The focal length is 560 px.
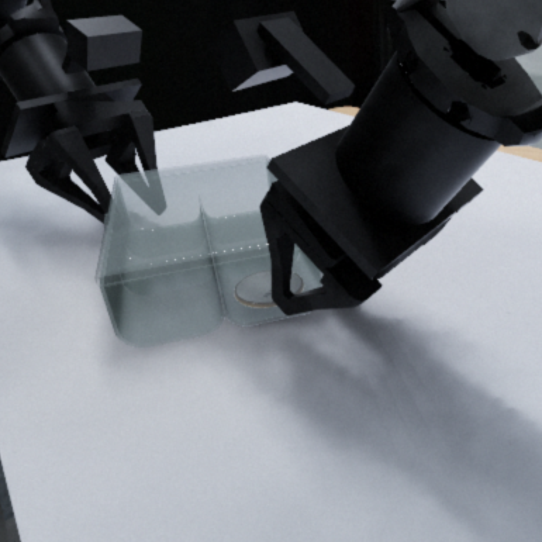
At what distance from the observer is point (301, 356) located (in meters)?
0.302

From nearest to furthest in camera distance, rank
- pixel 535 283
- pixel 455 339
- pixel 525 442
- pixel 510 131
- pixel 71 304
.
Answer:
1. pixel 510 131
2. pixel 525 442
3. pixel 455 339
4. pixel 535 283
5. pixel 71 304

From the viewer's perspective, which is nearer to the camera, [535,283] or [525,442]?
[525,442]

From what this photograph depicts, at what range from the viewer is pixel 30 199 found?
1.961ft

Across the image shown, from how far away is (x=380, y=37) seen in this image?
1671 millimetres

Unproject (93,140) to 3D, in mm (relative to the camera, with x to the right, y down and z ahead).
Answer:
(-145, -109, 491)

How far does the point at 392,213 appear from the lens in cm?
23.9

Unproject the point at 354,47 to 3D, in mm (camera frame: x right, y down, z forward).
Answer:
(291, -771, 1926)

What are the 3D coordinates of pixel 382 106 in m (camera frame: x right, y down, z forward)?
(0.044, -0.065, 0.218)

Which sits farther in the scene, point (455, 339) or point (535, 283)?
point (535, 283)

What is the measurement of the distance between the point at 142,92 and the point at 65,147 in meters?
1.457

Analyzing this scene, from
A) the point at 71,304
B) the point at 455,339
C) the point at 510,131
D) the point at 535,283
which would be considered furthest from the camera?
the point at 71,304

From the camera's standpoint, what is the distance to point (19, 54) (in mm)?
450

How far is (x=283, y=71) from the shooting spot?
28.4 cm

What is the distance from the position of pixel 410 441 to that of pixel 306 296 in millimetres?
92

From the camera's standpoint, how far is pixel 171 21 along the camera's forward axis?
5.698ft

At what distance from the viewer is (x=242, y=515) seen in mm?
218

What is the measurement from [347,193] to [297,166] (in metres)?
0.024

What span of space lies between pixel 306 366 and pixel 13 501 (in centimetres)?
14.0

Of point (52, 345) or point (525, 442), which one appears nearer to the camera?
point (525, 442)

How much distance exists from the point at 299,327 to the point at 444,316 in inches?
3.35

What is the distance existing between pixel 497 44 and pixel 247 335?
20.9cm

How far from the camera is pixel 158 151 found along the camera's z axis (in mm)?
713
